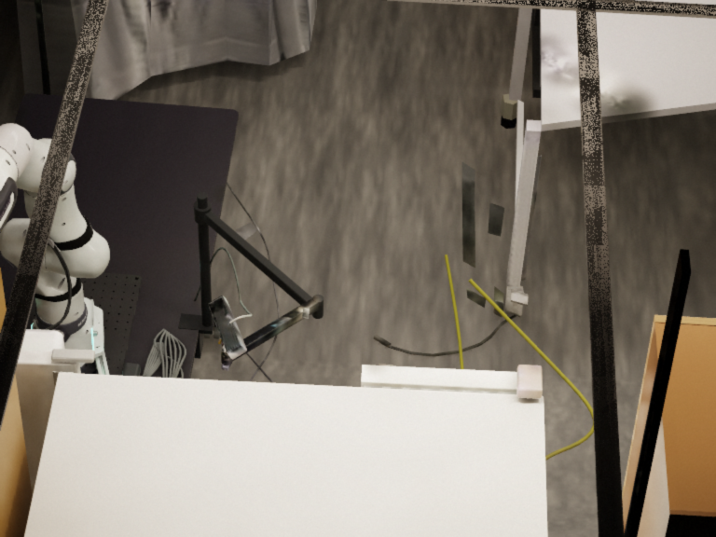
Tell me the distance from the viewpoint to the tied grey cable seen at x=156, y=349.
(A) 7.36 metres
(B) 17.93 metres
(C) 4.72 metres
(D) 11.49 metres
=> (C)
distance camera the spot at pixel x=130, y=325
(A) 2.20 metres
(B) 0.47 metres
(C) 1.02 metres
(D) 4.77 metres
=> (D)
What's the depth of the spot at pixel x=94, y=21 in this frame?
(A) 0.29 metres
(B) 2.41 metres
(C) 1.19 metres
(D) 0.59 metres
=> (B)
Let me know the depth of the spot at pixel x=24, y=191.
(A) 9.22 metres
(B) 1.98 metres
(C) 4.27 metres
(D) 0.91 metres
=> (C)
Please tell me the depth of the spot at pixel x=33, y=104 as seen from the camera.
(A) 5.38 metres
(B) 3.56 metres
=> (A)
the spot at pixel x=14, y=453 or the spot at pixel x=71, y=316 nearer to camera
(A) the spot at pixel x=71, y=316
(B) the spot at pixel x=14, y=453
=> (B)
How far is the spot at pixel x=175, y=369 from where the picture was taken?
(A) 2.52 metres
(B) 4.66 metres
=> (B)
